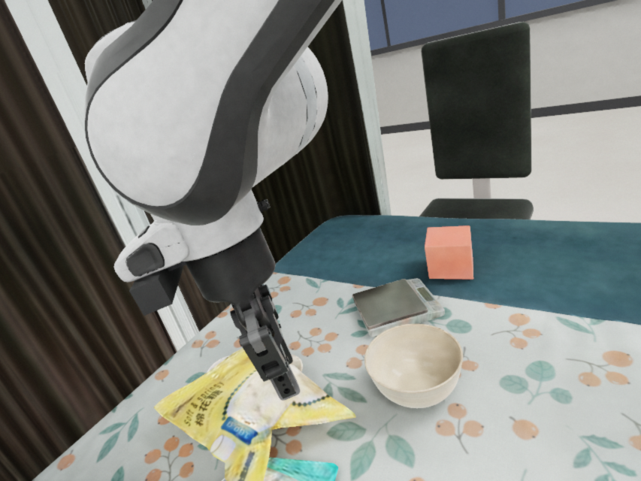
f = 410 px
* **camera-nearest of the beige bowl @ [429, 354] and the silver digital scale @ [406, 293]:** The beige bowl
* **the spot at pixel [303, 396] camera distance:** 49.4 cm
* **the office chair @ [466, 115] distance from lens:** 145.6 cm
